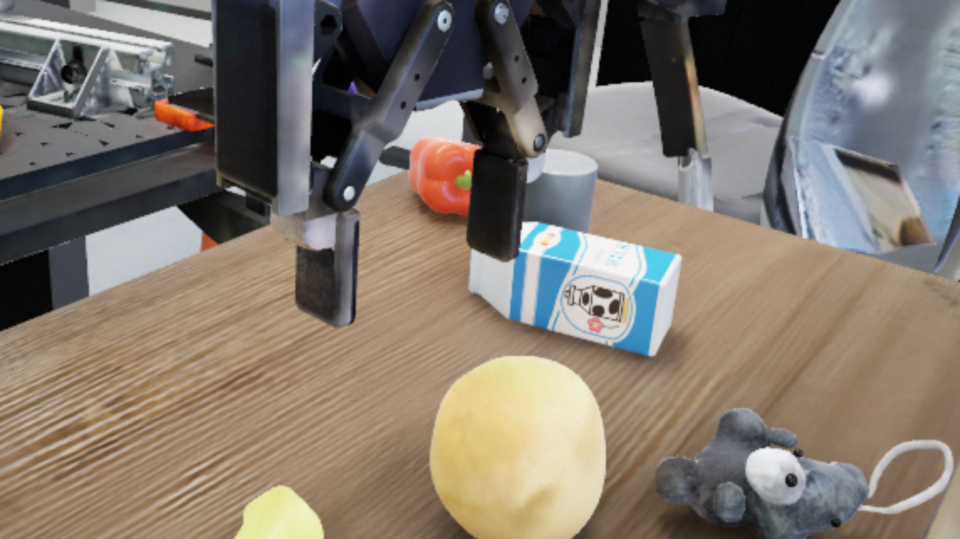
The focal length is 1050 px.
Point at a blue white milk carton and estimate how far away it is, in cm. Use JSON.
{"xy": [576, 294], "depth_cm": 51.6}
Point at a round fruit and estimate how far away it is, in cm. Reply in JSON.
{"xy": [546, 455], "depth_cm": 34.5}
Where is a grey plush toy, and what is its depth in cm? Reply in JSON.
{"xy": [831, 497], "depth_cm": 36.8}
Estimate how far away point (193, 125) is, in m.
0.68
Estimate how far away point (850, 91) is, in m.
1.06
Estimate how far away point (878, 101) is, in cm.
109.0
